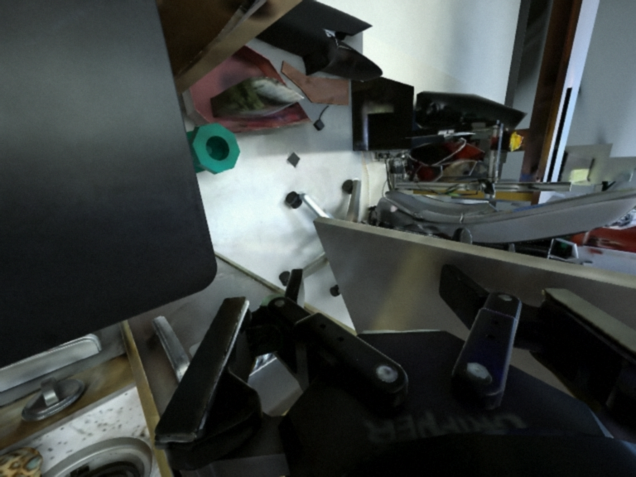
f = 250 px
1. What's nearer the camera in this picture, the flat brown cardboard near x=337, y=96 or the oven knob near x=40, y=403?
the oven knob
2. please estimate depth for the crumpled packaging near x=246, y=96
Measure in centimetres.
72 centimetres
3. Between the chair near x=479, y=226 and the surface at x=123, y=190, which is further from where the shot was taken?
the chair near x=479, y=226
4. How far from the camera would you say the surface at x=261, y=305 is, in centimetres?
12 centimetres
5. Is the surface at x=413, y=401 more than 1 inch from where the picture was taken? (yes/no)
yes
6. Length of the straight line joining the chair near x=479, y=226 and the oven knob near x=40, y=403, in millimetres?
1123 millimetres
